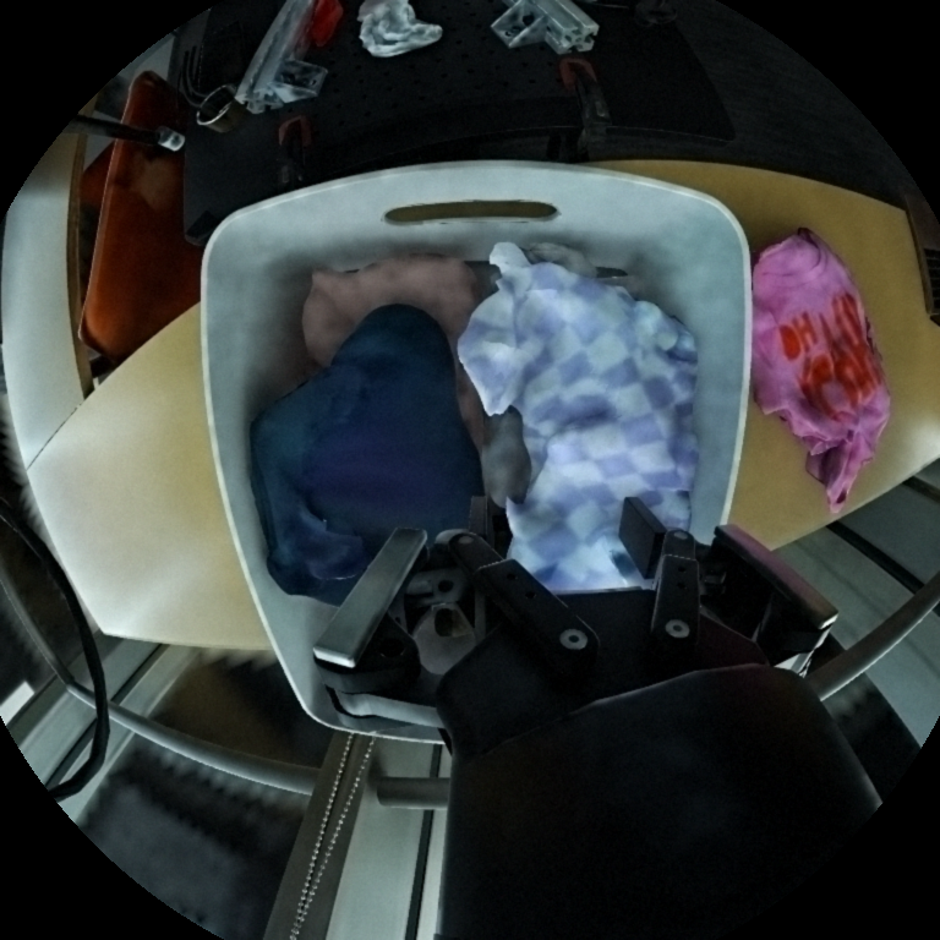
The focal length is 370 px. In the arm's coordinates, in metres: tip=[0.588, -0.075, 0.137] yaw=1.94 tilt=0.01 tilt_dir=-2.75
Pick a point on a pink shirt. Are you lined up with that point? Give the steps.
Pink shirt: at (805, 383)
Going straight down, the gripper lands at: (544, 482)
Offset right in the image: about 0.299 m
Offset up in the image: about 0.073 m
Image right, in the arm's axes = (cos(yaw), sin(yaw)) = (cos(1.94), sin(1.94)) = (-0.361, 0.933)
Image up, in the arm's axes = (-sin(yaw), cos(yaw)) = (-0.933, -0.361)
Move = offset right * image right + offset up * image up = 0.299 * (-0.361, 0.933) + 0.073 * (-0.933, -0.361) = (-0.176, 0.253) m
New position = tip + move = (0.588, -0.075) + (-0.176, 0.253) = (0.412, 0.178) m
Length of the move = sqrt((-0.176)^2 + 0.253^2) = 0.308 m
Lined up (within 0.02 m)? 0.308 >= 0.02, so no
